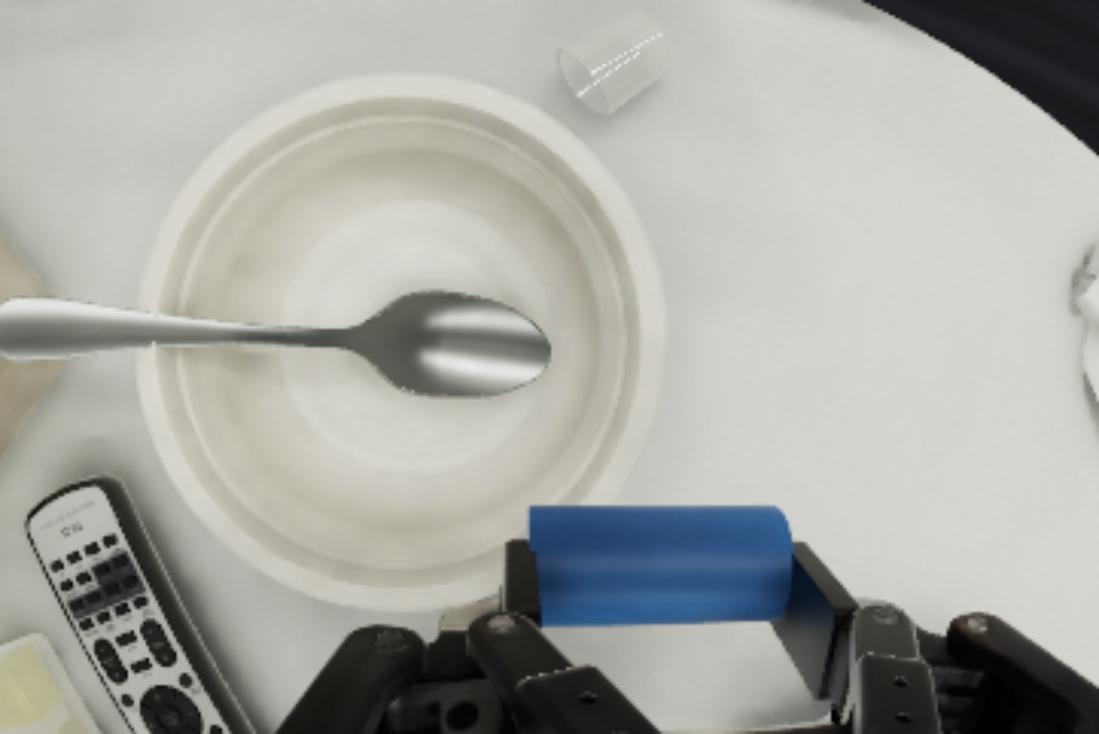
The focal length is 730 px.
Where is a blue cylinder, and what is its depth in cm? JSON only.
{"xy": [710, 558], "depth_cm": 15.8}
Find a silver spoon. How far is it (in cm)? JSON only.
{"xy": [467, 351], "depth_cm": 24.3}
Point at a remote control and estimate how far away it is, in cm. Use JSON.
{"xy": [172, 714], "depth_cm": 25.3}
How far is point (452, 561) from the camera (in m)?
0.216
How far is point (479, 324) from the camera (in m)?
0.240
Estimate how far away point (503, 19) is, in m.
0.226
